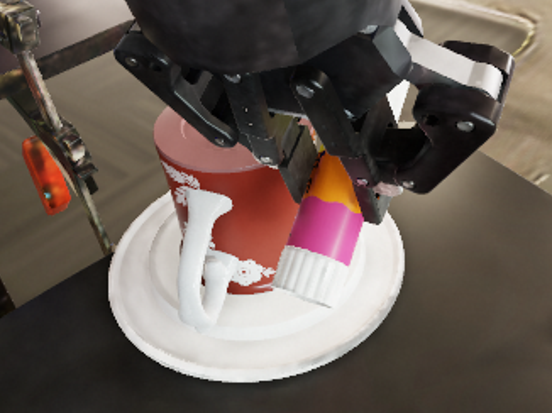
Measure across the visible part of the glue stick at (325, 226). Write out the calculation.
Physical size ≈ 2.9 cm
Endpoints: (296, 216), (358, 238)
Apparent size = √((358 - 296)² + (238 - 216)²) = 66 px
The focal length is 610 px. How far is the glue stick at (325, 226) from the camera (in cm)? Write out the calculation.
Depth = focal length · physical size / apparent size = 610 · 2.9 / 66 = 26.8 cm
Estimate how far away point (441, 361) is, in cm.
33.9
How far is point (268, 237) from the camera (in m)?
0.344
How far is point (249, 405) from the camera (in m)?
0.323
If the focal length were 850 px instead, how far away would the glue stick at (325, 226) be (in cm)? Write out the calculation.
Depth = focal length · physical size / apparent size = 850 · 2.9 / 66 = 37.3 cm
